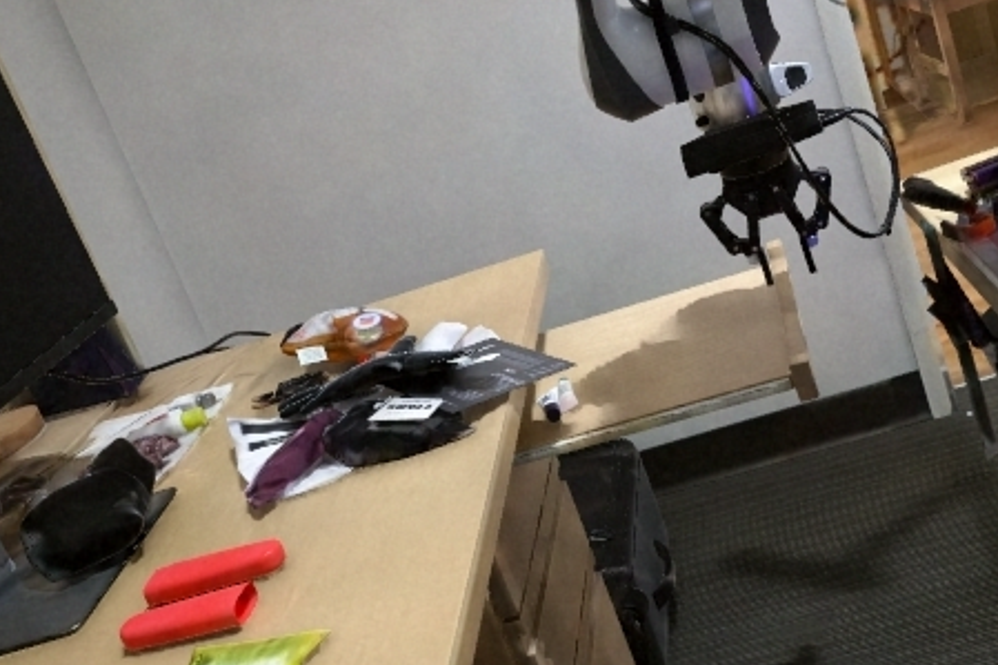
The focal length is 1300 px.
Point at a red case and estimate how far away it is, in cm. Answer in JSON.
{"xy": [225, 601], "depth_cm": 96.8}
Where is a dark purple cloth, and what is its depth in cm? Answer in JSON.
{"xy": [267, 474], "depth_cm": 118.8}
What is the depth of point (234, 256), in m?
2.493
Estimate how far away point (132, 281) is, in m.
2.318
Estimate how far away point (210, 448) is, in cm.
137.8
